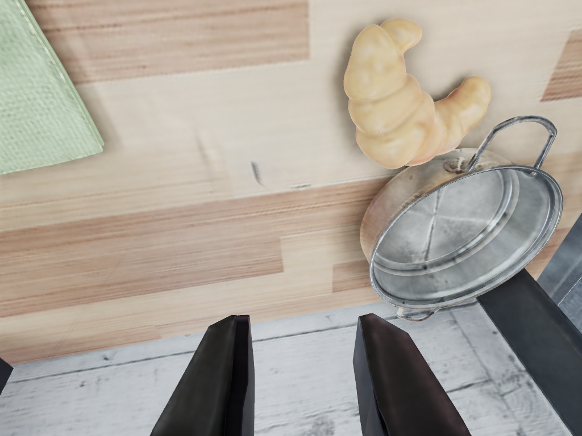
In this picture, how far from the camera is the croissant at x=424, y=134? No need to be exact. 12 centimeters.
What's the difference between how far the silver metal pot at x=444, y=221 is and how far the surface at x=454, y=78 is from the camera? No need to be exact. 5 centimeters.
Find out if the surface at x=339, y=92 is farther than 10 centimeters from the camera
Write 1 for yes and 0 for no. 1
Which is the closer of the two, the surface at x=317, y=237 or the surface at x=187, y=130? The surface at x=187, y=130.
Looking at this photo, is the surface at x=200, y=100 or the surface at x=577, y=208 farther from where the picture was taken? The surface at x=577, y=208.
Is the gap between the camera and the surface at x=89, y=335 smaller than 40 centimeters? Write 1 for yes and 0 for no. 1
